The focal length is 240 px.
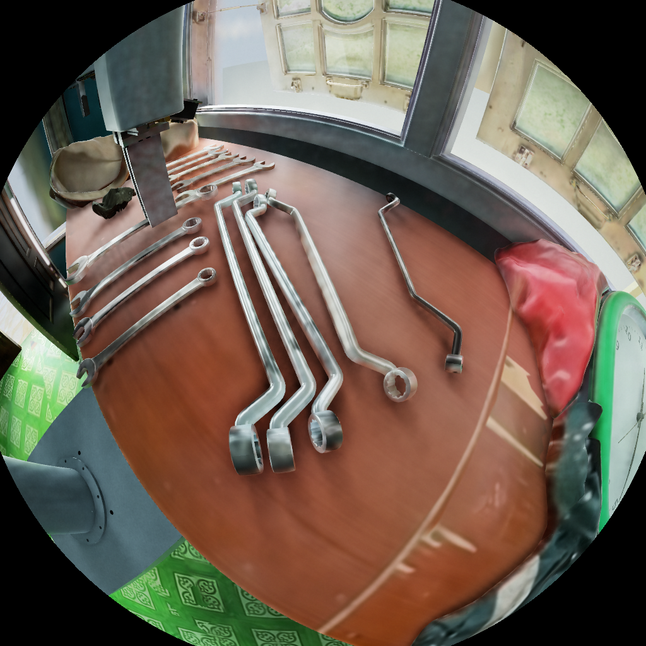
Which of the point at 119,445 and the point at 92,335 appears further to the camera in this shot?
the point at 92,335

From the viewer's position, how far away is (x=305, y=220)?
0.21 metres

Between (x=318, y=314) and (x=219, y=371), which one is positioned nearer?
(x=219, y=371)

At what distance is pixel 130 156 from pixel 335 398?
231 mm

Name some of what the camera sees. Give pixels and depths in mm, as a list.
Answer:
- long offset ring wrench (276, 440): 90 mm
- red plastic bag (551, 292): 141 mm
- large combination wrench (82, 260): 138 mm

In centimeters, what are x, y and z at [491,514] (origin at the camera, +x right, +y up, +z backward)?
(10.4, -11.8, -8.7)

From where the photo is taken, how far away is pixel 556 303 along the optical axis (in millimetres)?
136

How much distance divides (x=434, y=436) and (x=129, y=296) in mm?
228

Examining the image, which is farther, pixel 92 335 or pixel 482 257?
pixel 482 257

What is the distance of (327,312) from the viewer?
0.508 ft

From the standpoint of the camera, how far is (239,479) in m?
0.09

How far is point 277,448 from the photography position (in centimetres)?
8.7

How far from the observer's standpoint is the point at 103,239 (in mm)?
179

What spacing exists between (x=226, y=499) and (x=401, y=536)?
0.297 ft

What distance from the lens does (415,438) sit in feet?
0.38

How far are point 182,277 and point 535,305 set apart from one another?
11.86 inches

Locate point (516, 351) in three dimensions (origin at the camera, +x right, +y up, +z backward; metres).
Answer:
(0.165, -0.024, -0.156)

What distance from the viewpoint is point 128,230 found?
6.49 inches
